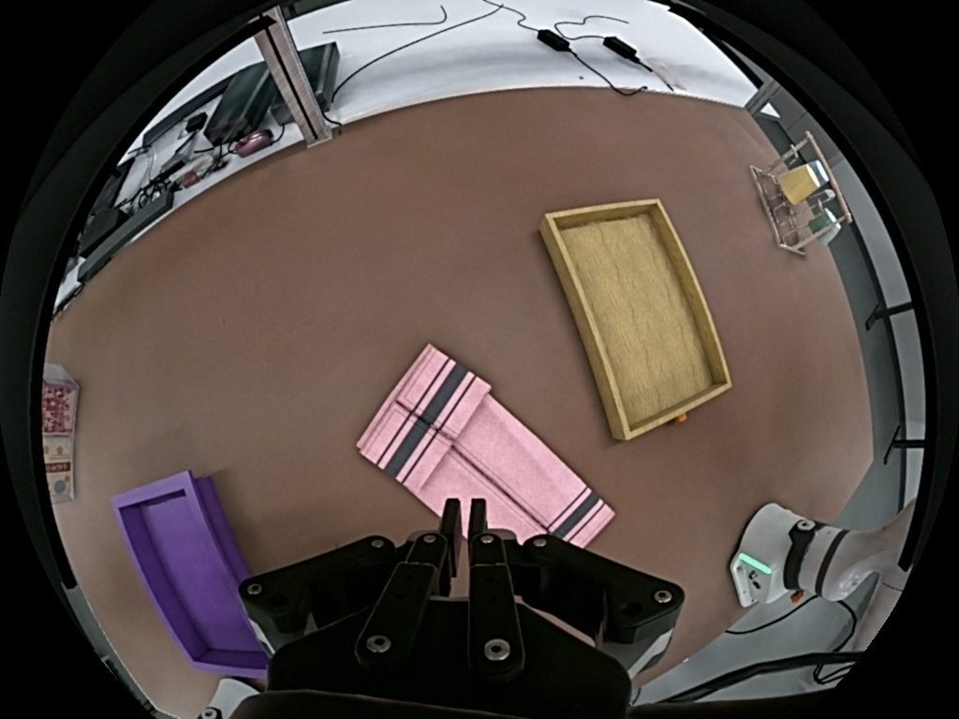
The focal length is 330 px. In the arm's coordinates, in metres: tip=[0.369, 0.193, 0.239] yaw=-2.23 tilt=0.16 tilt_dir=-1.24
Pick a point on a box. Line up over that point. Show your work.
Box: at (660, 342)
Where the gripper would land: (461, 450)
Gap right in the picture ≈ 0.294 m
Gap up in the picture ≈ 0.134 m
Picture right, in the arm's axes = (cos(yaw), sin(yaw)) = (cos(-2.23), sin(-2.23)) = (-0.612, -0.790)
Picture up, in the arm's axes = (-sin(yaw), cos(yaw)) = (0.790, -0.612)
Move = gap right · picture right + gap up · picture up = 0.294 · (-0.612, -0.790) + 0.134 · (0.790, -0.612) = (-0.074, -0.314) m
Target = tip + move = (0.369, 0.193) + (-0.074, -0.314) = (0.295, -0.121) m
Length of the move = √((-0.074)² + (-0.314)²) = 0.323 m
Already lined up (within 0.02 m)? 0.323 ≥ 0.02, so no
